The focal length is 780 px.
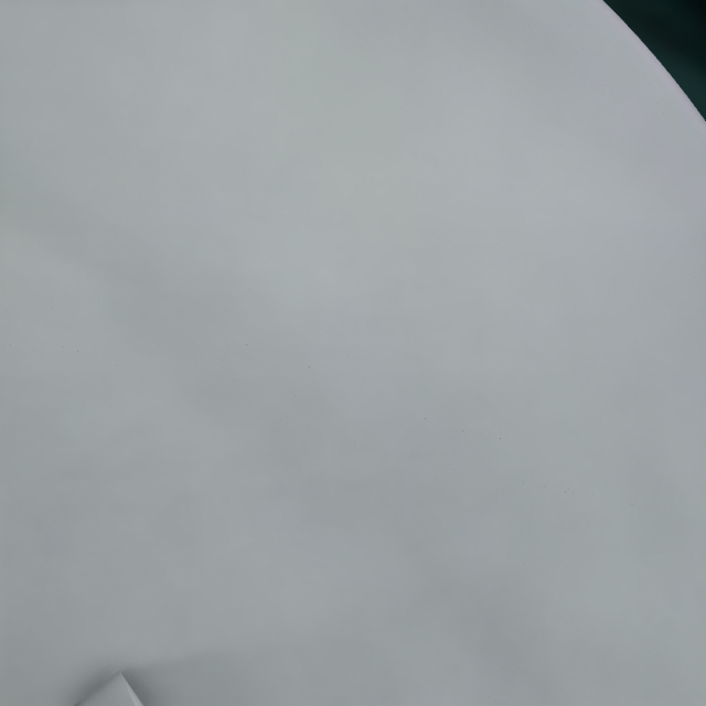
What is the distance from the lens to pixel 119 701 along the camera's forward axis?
0.182 meters

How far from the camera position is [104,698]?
190 mm

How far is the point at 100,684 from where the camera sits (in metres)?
0.202

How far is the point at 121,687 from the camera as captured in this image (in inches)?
7.47

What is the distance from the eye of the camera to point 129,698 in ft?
0.589

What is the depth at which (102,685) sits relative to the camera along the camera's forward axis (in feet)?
0.657

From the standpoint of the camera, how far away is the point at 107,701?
18.7 cm

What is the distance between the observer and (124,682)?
0.632 ft

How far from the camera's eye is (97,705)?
0.188 metres
